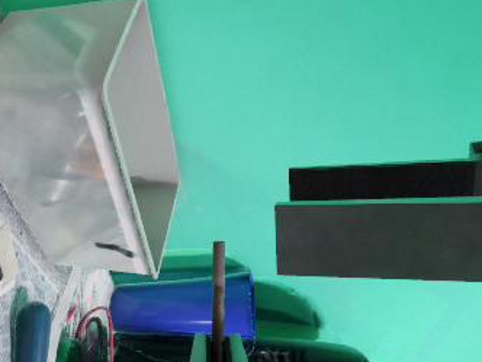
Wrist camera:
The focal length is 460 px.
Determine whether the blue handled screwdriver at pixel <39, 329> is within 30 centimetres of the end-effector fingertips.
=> Yes
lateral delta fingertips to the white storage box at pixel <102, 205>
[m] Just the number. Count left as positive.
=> +0.070
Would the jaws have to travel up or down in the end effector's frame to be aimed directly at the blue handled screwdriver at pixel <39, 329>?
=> down
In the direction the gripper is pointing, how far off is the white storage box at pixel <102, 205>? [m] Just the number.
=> 0.109
